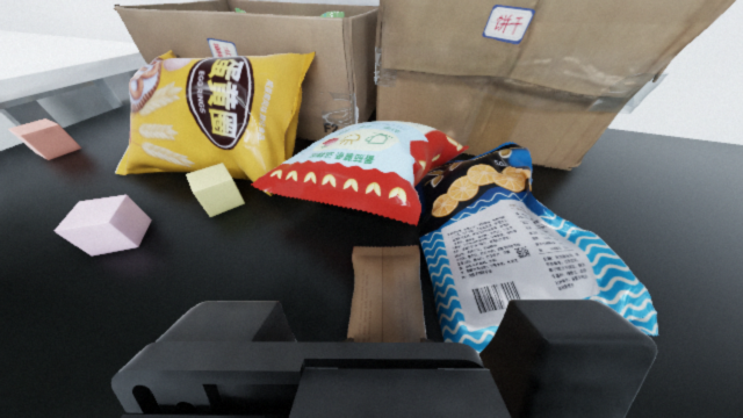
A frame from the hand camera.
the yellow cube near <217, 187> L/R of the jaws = left
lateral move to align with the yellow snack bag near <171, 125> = left: 0.215 m
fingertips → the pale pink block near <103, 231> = 0.240 m
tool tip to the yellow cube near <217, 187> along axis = 0.100 m
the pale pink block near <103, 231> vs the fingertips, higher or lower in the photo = higher
